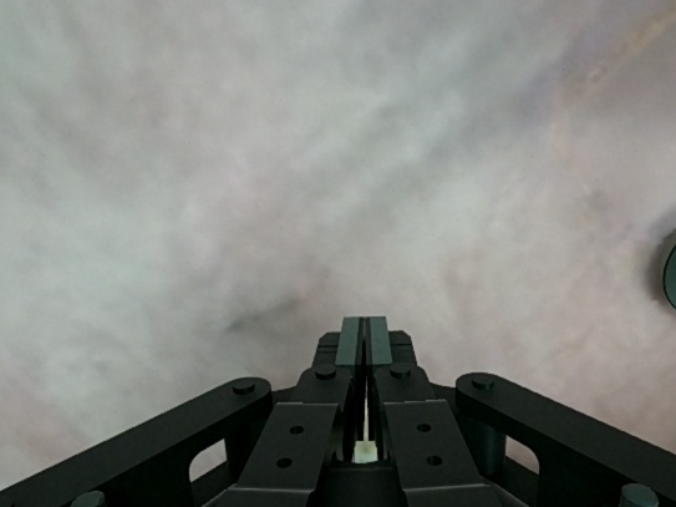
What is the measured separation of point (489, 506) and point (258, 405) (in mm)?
58

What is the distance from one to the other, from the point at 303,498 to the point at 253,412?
0.043 meters

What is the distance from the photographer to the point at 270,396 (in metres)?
0.110

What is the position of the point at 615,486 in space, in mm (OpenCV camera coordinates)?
(46, 39, 78)

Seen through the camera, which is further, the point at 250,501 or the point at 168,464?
the point at 168,464

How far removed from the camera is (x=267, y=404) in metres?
0.109

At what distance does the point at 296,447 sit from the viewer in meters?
0.081

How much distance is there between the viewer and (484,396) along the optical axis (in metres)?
0.102

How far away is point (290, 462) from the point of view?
0.078 m

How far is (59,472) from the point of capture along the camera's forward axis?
8.6 cm

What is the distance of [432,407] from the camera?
0.090 m

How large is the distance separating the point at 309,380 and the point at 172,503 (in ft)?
0.121

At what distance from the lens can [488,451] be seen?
4.12 inches

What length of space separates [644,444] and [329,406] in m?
0.057

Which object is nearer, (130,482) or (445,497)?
(445,497)

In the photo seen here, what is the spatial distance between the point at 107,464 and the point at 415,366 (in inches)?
2.64

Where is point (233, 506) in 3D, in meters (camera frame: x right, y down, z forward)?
(-0.014, 0.034, 0.065)

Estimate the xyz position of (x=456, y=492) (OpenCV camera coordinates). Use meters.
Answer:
(0.016, 0.033, 0.065)

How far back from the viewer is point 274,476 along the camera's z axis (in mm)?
74
